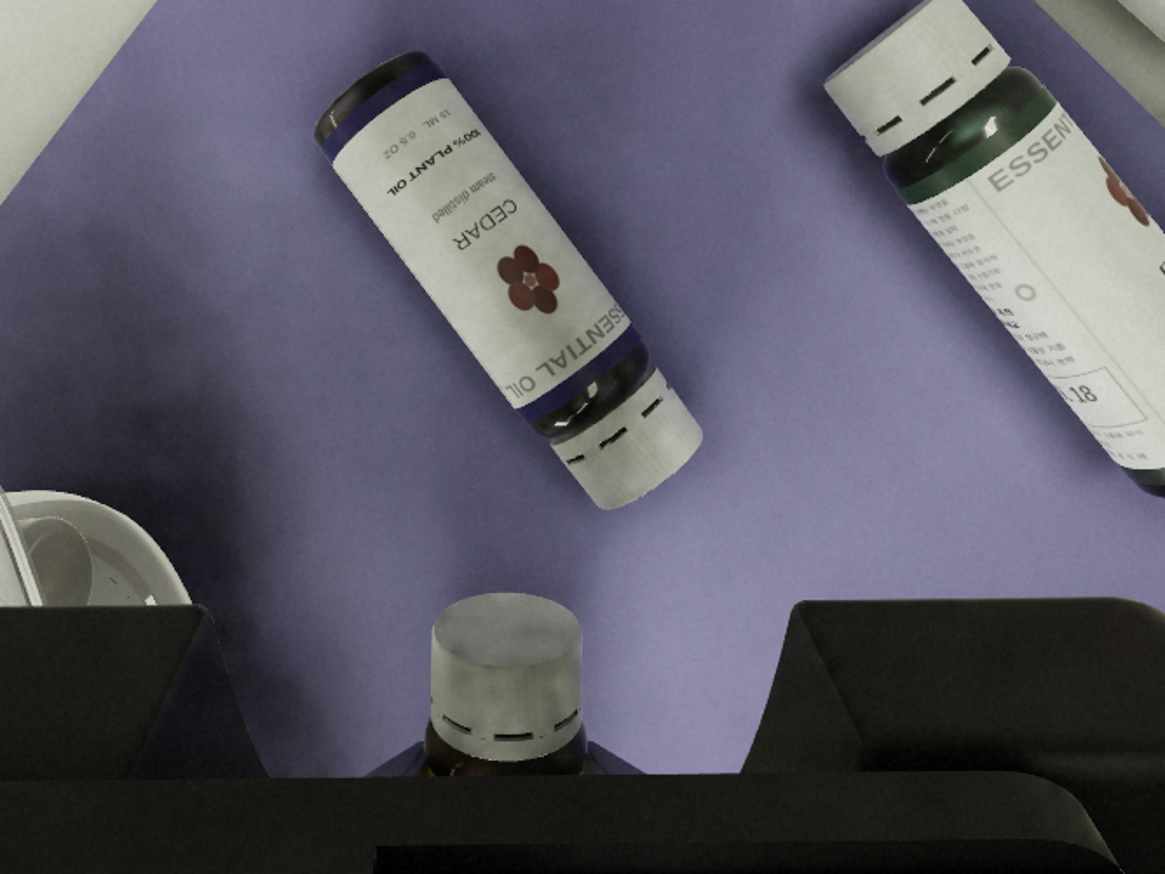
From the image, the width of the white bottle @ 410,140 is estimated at 1 inch.
